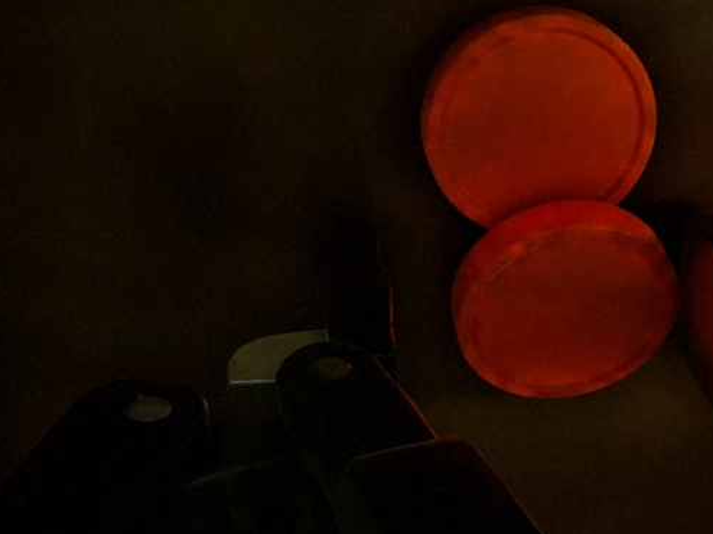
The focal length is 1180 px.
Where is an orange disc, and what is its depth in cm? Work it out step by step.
Position in the image: (566, 338)
Edges: (456, 334), (670, 263)
Size in pixels = sqrt((670 - 456)^2 + (334 - 263)^2) = 225 px
Physical size ≈ 3.1 cm
Distance = focal length * physical size / size in pixels = 1180 * 3.1 / 225 = 16.3 cm
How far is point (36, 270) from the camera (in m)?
0.168
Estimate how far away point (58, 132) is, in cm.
16.2
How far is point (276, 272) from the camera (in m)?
0.171
